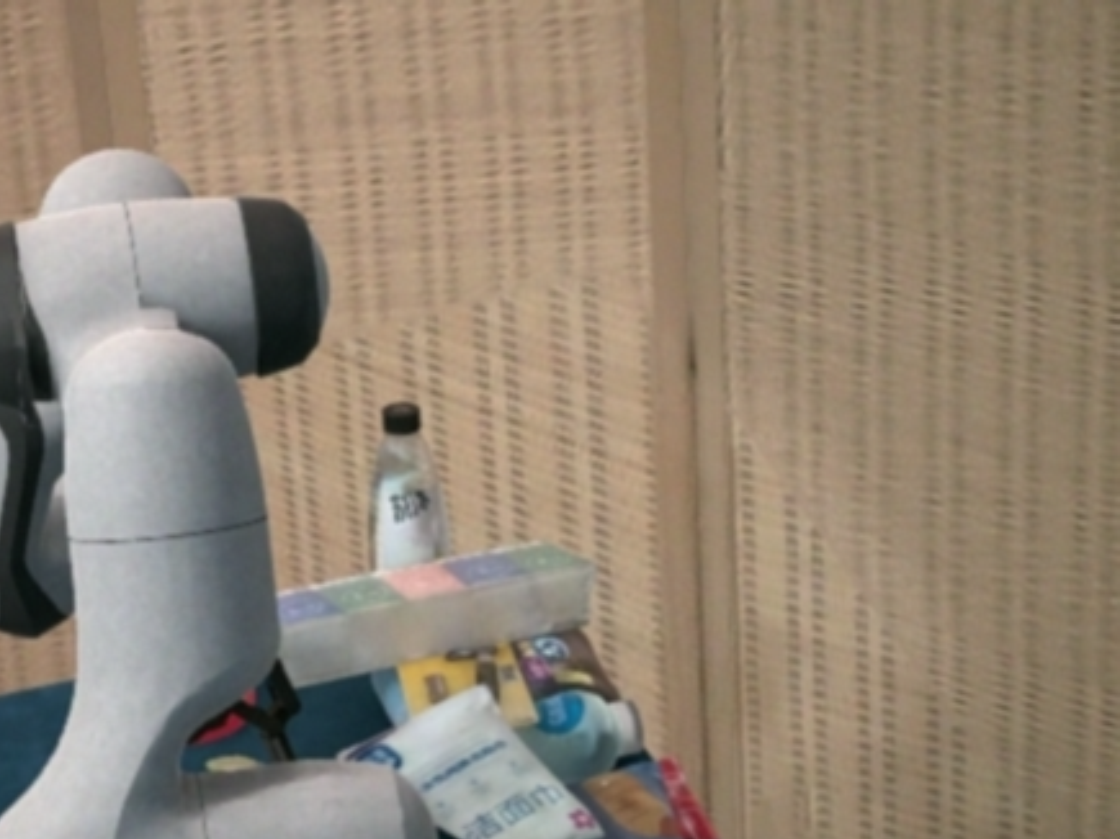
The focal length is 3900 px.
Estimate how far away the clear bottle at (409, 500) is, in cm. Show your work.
Real size ≈ 5.7 cm
Edges: (371, 500), (444, 500)
Apparent size = 444 - 371 = 73 px
Distance = focal length × real size / apparent size = 3900 × 5.7 / 73 = 304.5 cm
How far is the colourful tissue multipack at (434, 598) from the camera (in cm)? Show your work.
Real size ≈ 7.6 cm
Edges: (427, 561), (446, 653)
Apparent size = √((446 - 427)² + (653 - 561)²) = 94 px
Distance = focal length × real size / apparent size = 3900 × 7.6 / 94 = 315.3 cm
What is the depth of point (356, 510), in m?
3.78
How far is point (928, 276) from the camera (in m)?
3.48
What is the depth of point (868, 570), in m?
3.66
